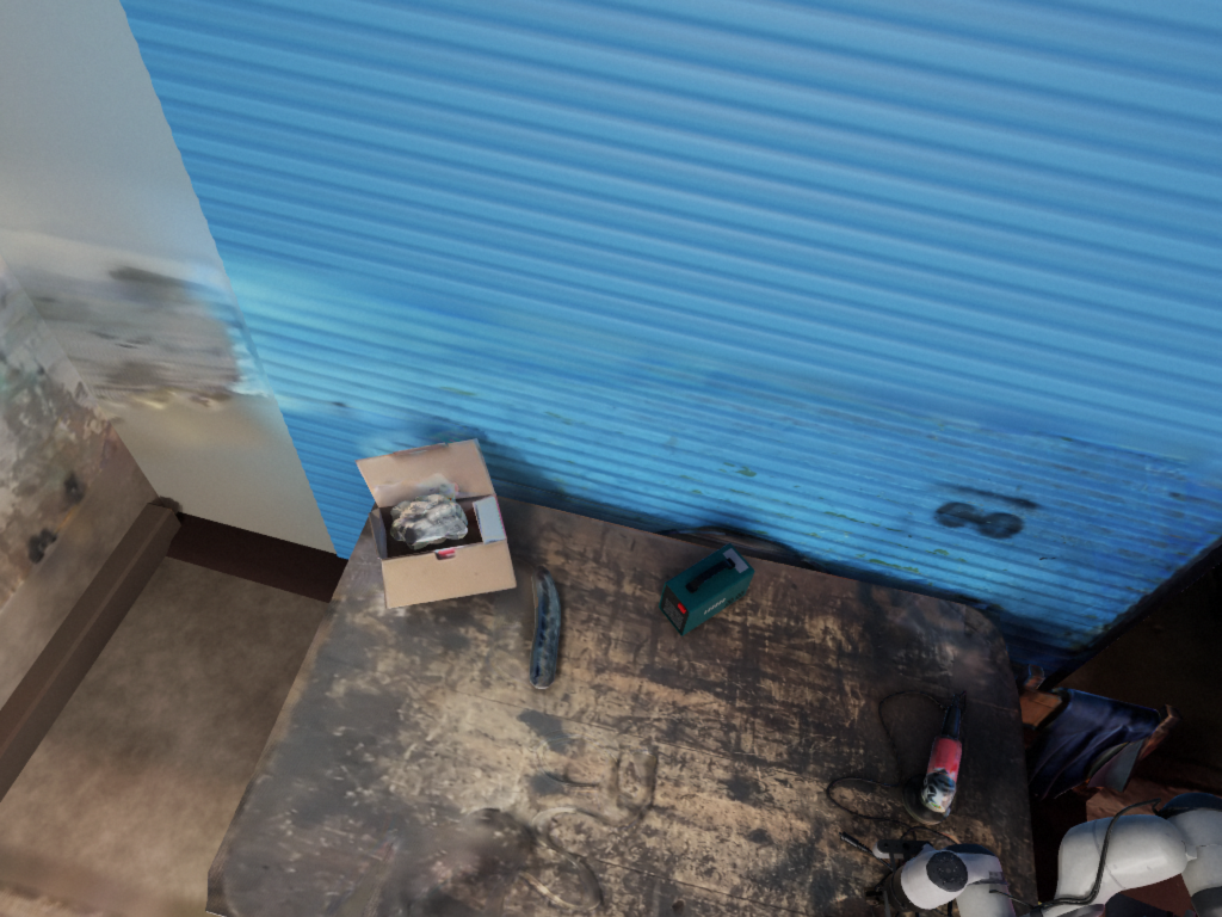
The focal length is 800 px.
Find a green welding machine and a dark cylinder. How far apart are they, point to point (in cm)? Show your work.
Green welding machine: pixel (727, 578), depth ≈ 212.5 cm
Dark cylinder: pixel (544, 660), depth ≈ 204.1 cm
Gap across the image ≈ 51.5 cm
Depth gap = 212.5 - 204.1 = 8.4 cm
Distance = sqrt(gap across the image^2 + depth gap^2) = sqrt(51.5^2 + 8.4^2) = 52.2 cm
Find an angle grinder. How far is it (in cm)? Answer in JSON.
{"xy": [936, 800], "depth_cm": 188.0}
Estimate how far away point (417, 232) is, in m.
1.817
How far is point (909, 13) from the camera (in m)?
1.231
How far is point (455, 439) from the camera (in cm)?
240.4
